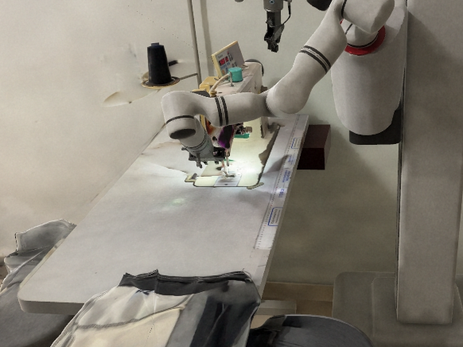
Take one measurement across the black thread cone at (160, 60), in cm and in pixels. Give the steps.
True span ≈ 12.9 cm
Endpoints: (160, 44), (160, 85)
Apparent span = 85 - 44 = 41 px
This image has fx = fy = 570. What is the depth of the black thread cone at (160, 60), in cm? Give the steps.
Depth = focal length · true span / apparent span = 570 · 12.9 / 41 = 179.3 cm
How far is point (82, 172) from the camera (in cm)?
231.3
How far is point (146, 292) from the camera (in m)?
1.01
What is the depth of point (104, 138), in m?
2.22
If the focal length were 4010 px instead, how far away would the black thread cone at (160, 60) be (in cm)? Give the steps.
Depth = focal length · true span / apparent span = 4010 · 12.9 / 41 = 1261.7 cm
